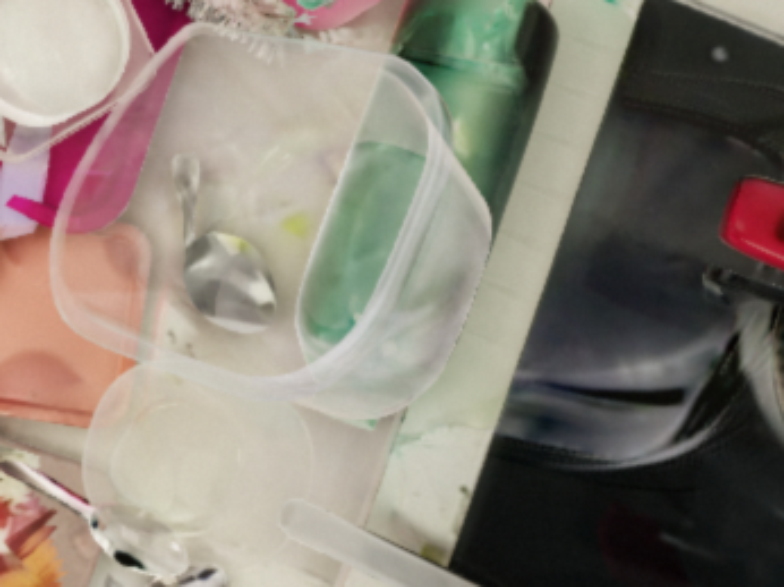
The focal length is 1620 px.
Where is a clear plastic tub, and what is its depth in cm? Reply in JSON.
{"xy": [291, 109], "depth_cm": 74.2}
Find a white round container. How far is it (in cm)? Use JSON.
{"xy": [71, 16], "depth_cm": 70.8}
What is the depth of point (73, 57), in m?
0.70
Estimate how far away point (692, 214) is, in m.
0.77
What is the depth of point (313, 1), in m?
0.66
